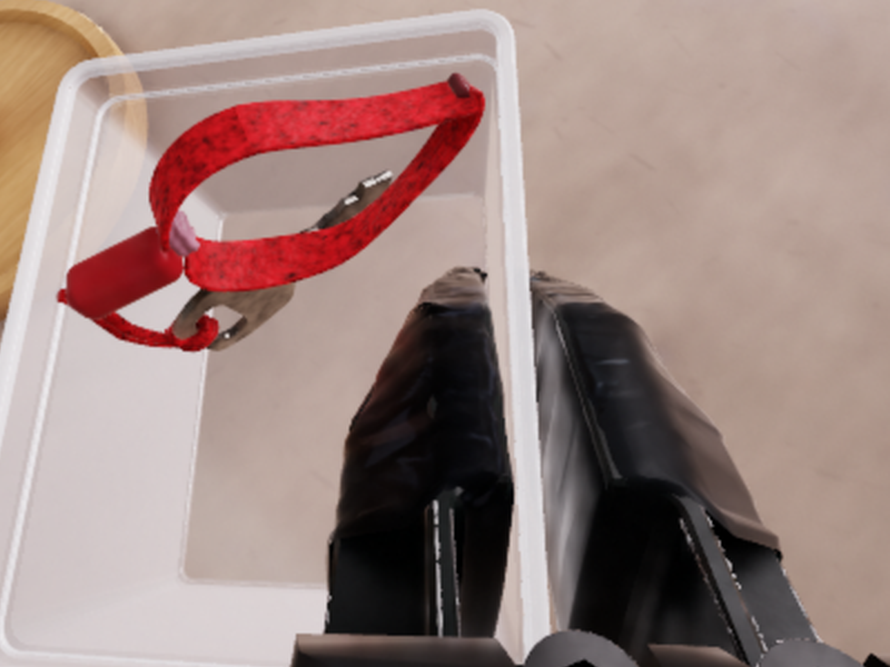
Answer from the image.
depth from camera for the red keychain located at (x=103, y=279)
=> It's 0.10 m away.
